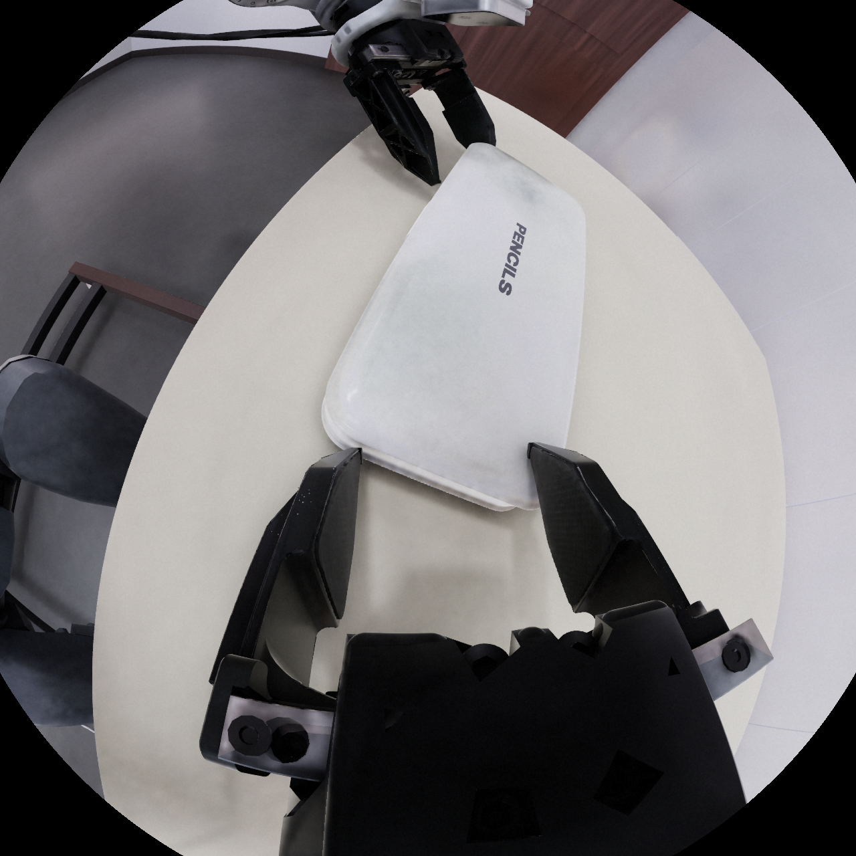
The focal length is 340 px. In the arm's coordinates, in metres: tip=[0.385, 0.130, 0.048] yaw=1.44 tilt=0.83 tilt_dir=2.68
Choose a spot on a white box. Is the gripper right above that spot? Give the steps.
White box: at (499, 233)
Where the gripper would land: (426, 460)
Error right in the image ≈ 0.026 m
Error up in the image ≈ 0.096 m
Image right, in the arm's axes = (cos(yaw), sin(yaw)) = (cos(1.44), sin(1.44)) = (0.130, 0.991)
Image up, in the arm's axes = (-sin(yaw), cos(yaw)) = (-0.991, 0.130)
Move = error right · image right + error up · image up = 0.026 · (0.130, 0.991) + 0.096 · (-0.991, 0.130) = (-0.092, 0.038) m
New position = tip + move = (0.385, 0.130) + (-0.092, 0.038) = (0.293, 0.168) m
Length of the move = √((-0.092)² + 0.038²) = 0.100 m
Lined up (within 0.02 m)? 0.100 ≥ 0.02, so no
